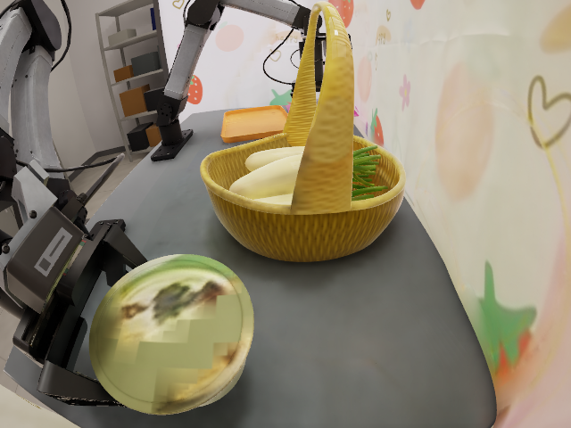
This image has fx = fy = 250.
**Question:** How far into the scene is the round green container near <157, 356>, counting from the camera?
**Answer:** Depth: 11.4cm.

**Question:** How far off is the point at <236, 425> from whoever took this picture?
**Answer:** Depth: 16.0cm.

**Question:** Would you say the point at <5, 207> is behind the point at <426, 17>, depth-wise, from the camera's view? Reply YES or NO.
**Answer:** NO

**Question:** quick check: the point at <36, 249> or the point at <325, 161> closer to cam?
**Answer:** The point at <36, 249> is in front.

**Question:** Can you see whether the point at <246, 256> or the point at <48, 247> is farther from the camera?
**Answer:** the point at <246, 256>

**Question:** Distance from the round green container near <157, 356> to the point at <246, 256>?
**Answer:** The distance is about 21.1cm.

